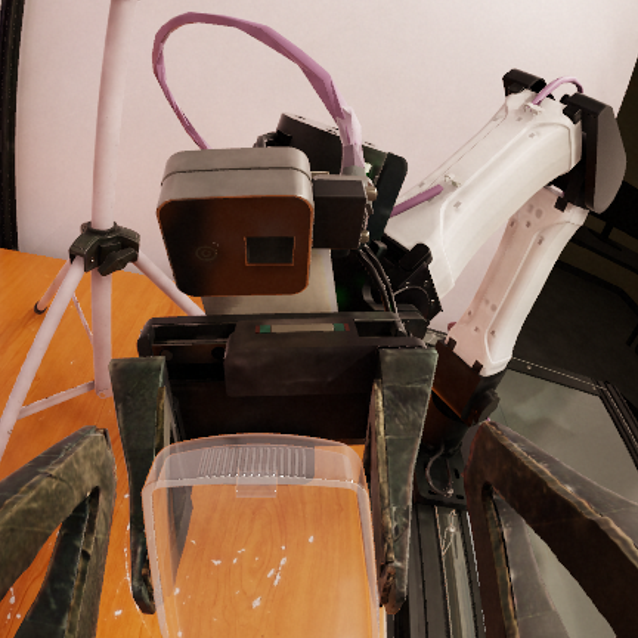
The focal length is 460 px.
Input: Which of these is nearer to the robot's fingertips: the point at (307,426) or the point at (2,471)?
Output: point at (307,426)
